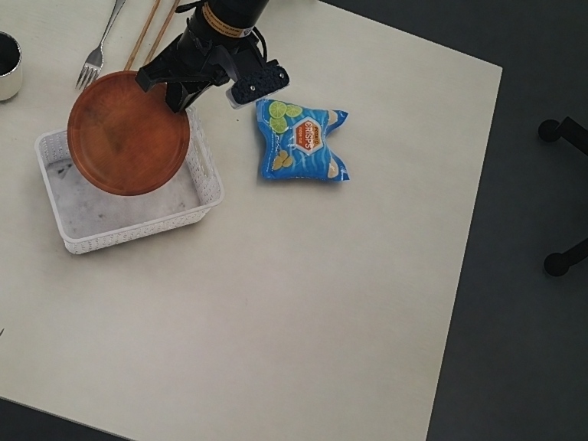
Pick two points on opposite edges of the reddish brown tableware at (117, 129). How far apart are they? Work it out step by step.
Physical size ≈ 14.7 cm
Edge pixels: (71, 110), (185, 158)
Apparent size = √((185 − 71)² + (158 − 110)²) = 124 px
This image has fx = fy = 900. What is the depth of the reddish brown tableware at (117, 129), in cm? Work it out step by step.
Distance from the camera = focal length × physical size ÷ apparent size = 900 × 14.7 ÷ 124 = 106.7 cm
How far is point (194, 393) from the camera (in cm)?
115.4
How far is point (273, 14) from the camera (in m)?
1.340
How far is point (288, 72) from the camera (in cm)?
131.5
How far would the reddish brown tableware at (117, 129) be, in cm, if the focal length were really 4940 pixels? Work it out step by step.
Distance from the camera = focal length × physical size ÷ apparent size = 4940 × 14.7 ÷ 124 = 585.6 cm
